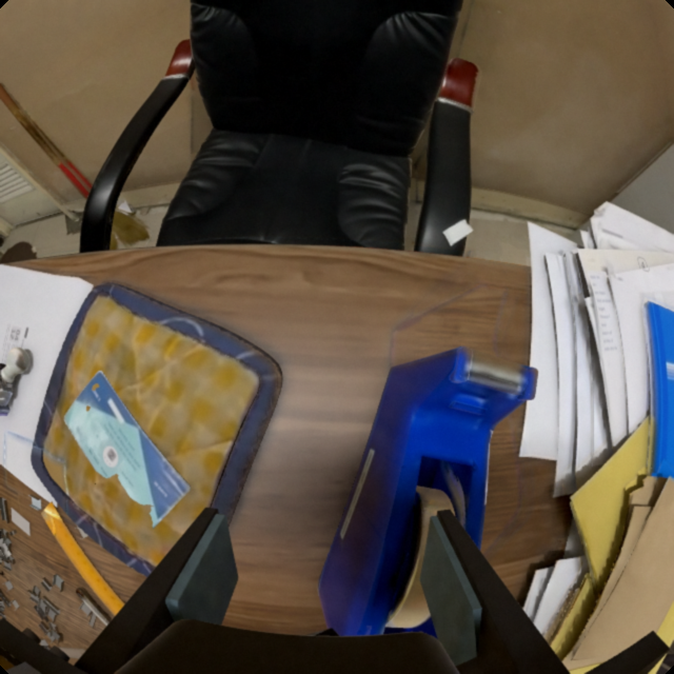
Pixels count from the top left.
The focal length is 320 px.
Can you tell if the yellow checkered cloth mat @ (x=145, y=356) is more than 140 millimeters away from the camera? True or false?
true

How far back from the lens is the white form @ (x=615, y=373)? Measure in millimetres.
roughly 203 millimeters

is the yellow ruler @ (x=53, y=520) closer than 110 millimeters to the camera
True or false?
false

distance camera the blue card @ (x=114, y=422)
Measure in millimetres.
roughly 202 millimeters

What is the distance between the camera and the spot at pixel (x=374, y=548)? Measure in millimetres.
roughly 138 millimeters

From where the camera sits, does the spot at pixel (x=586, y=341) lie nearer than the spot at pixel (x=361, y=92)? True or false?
true

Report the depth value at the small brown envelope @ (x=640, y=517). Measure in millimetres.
roughly 148 millimeters

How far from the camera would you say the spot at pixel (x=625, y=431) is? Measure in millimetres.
roughly 195 millimeters

